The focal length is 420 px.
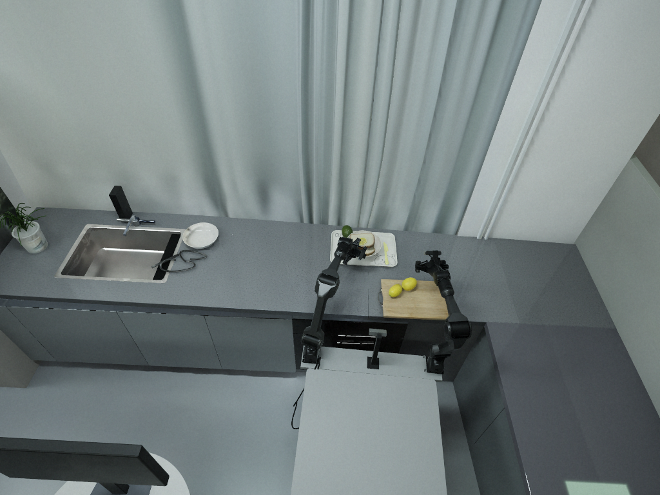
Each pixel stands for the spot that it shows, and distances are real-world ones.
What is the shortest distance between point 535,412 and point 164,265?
195.4 centimetres

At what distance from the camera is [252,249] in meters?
2.380

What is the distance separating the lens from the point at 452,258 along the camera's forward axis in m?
2.373

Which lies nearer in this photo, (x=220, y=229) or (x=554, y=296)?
(x=554, y=296)

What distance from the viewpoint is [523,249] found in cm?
244.0

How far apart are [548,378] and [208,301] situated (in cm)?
164.5

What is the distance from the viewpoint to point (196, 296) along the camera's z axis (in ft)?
7.046

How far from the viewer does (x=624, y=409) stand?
1812mm

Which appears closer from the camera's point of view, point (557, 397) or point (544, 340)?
point (557, 397)

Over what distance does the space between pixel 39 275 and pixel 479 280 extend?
7.658ft

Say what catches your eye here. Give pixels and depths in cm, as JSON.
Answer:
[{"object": "black rectangular block", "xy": [124, 208], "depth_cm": 243.9}, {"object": "white dish", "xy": [205, 238], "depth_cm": 241.8}, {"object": "white container", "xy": [30, 242], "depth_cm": 224.8}]

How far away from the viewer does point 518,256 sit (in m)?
2.398

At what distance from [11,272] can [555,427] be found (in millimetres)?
2727

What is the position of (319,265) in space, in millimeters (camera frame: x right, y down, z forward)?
(-58, 101, 2310)

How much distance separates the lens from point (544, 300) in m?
2.197

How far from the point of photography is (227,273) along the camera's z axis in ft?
7.400

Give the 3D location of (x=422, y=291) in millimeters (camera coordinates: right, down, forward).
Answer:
(481, 226, 2192)

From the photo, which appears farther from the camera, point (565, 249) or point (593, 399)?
point (565, 249)
